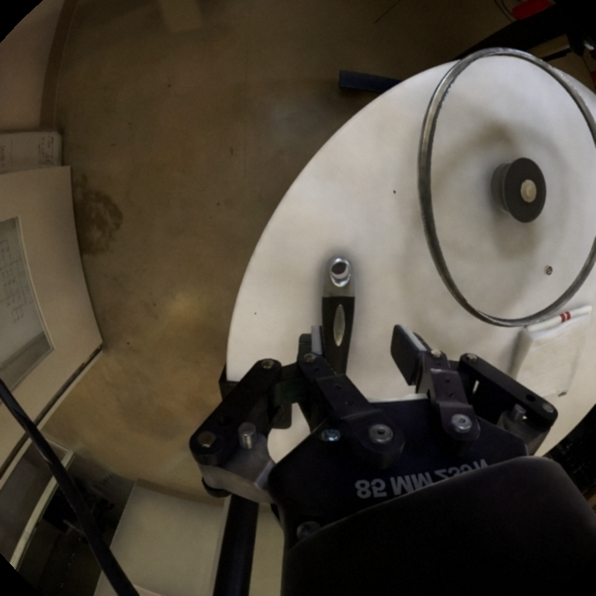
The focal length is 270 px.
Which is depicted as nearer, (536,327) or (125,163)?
(536,327)

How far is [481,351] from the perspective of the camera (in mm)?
273

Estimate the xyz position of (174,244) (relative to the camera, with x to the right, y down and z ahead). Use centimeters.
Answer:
(-48.4, -20.8, 96.8)

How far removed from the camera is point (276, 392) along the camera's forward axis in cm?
11.0

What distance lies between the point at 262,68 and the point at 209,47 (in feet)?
0.764

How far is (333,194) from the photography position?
20.8cm

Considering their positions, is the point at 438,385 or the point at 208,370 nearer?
the point at 438,385

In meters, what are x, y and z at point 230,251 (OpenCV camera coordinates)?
(-0.251, -0.172, 0.978)

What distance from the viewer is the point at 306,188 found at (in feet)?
0.678

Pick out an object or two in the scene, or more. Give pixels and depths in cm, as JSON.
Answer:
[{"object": "black spoon", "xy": [334, 326], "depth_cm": 23.0}, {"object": "white folded towel", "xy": [557, 351], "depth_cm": 24.9}, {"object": "glass pot lid", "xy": [538, 196], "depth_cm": 16.2}]

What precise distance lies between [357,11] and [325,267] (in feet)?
3.564

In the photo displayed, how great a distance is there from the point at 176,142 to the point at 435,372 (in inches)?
41.24

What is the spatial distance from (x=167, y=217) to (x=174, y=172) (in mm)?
176

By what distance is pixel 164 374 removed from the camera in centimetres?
125.6

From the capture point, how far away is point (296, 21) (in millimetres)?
597

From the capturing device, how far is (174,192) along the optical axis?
88.0 centimetres

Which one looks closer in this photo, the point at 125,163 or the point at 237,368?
the point at 237,368

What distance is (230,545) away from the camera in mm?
145
